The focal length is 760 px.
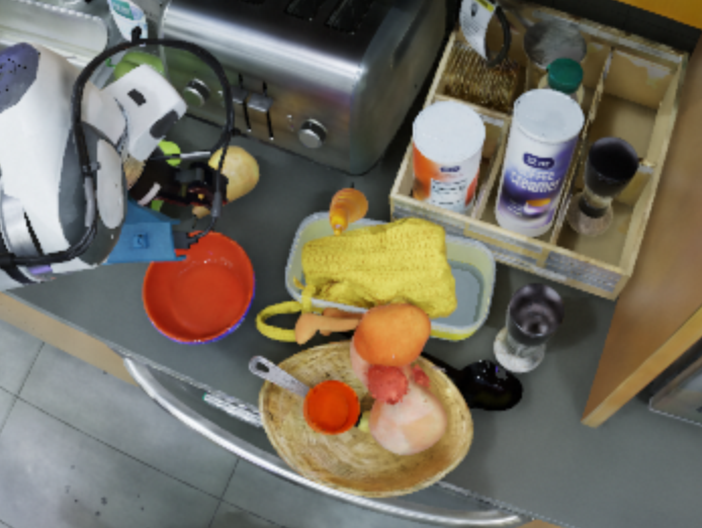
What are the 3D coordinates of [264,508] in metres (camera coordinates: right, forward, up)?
(-0.202, 1.668, -0.554)

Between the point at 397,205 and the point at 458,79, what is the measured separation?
17.6 centimetres

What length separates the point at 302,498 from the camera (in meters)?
1.67

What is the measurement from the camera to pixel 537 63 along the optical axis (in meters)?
0.91

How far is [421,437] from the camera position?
2.602ft

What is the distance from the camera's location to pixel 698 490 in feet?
2.65

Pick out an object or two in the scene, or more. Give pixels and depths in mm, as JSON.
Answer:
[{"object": "yellow cloth", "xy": [399, 274], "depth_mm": 865}, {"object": "silver toaster", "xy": [298, 57], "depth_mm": 844}]

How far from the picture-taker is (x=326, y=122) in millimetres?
890

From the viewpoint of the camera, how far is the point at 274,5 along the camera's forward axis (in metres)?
0.86

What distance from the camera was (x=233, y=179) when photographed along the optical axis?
94.9 cm

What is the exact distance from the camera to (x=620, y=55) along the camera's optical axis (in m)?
0.94

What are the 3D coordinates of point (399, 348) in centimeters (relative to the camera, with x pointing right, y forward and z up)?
(4.9, 77.6, -8.7)

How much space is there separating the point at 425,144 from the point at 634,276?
28.6cm
